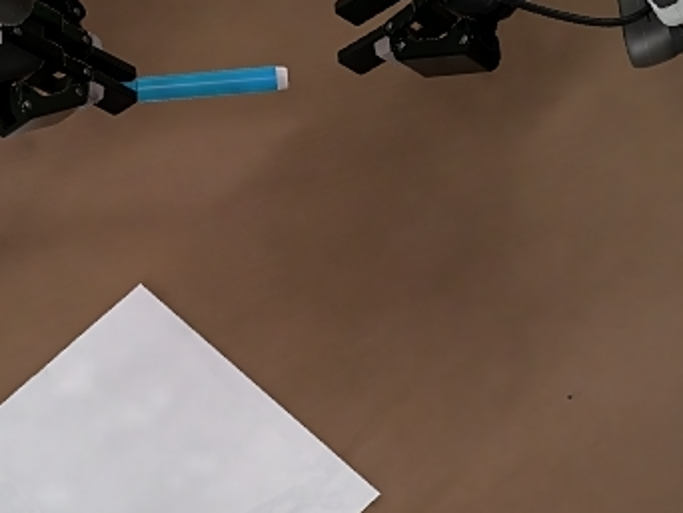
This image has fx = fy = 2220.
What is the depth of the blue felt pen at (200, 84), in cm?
134.9
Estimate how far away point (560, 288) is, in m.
1.39
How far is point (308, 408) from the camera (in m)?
1.36
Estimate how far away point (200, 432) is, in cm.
135.3
